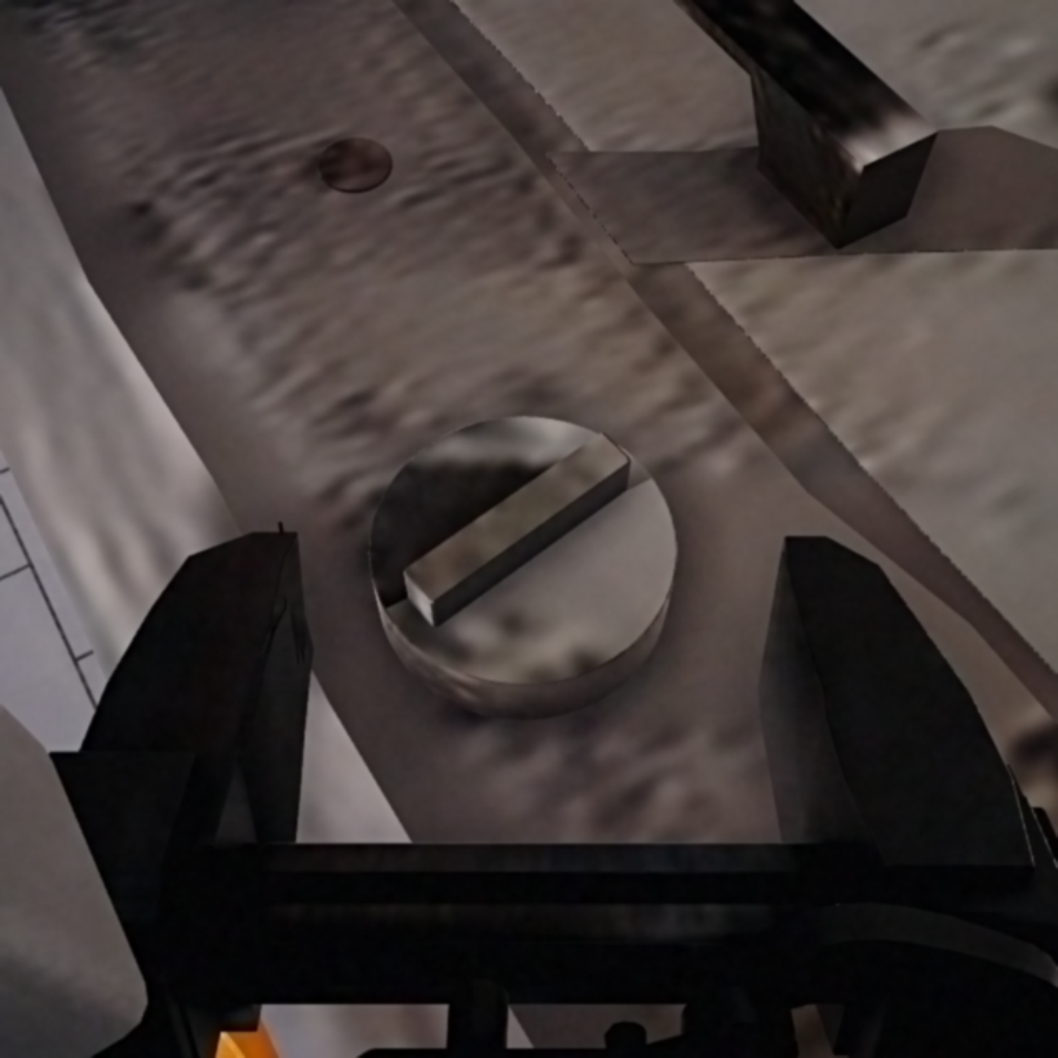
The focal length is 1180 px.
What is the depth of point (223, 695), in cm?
10.9
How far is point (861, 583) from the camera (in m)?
0.124
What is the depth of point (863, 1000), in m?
0.102
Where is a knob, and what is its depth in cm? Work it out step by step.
Pixel: (524, 526)
Opposite edges: (370, 530), (668, 604)
Apparent size = √((668 - 370)² + (604 - 530)²) = 307 px
Physical size ≈ 4.2 cm
Distance = focal length · physical size / apparent size = 1180 · 4.2 / 307 = 16.1 cm
